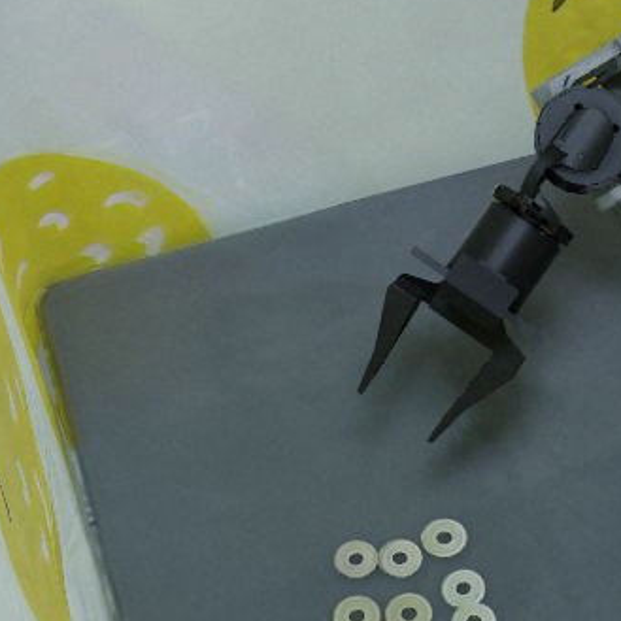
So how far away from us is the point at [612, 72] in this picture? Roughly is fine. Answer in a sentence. Looking through the camera, the point at [612, 72] is about 103 cm away.
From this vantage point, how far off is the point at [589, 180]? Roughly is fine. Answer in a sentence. The point at [589, 180] lies at roughly 99 cm from the camera.
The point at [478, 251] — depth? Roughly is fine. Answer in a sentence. From the viewpoint of this photo, the point at [478, 251] is 101 cm away.
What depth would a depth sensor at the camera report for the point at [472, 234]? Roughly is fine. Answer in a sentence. Relative to the camera, the point at [472, 234] sits at a depth of 102 cm.
